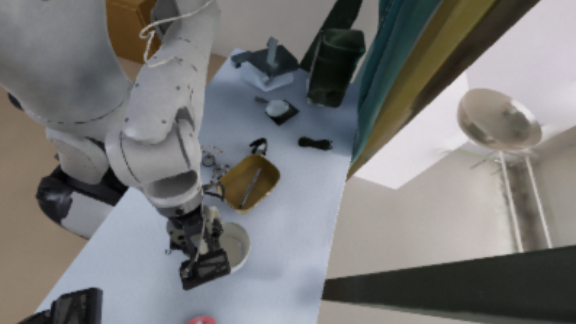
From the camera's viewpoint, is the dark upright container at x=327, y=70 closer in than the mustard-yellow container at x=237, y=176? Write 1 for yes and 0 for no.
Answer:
0
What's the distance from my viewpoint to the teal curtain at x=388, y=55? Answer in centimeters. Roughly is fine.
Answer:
48
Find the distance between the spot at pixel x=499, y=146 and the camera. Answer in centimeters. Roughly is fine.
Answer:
98
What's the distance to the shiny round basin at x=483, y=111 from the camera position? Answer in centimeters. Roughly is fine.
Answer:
118
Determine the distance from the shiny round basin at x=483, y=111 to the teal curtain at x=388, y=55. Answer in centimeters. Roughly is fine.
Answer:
103
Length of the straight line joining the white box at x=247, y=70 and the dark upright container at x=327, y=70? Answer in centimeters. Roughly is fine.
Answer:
31
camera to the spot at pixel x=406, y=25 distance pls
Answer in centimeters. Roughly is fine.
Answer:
42
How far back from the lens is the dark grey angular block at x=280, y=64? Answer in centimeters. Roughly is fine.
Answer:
83
